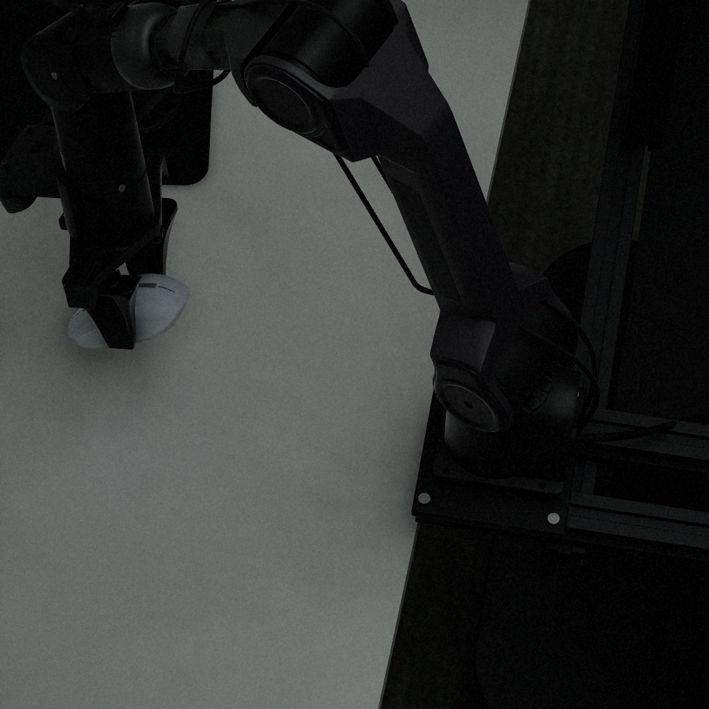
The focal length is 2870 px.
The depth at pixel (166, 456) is 7.0 ft.
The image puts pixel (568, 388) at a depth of 6.6 ft.
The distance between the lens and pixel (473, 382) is 6.3 ft.
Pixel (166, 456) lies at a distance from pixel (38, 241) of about 0.7 ft.
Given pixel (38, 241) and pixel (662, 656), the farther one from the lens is pixel (662, 656).
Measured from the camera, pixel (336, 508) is 7.0 ft away.
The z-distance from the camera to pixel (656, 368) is 7.1 ft.
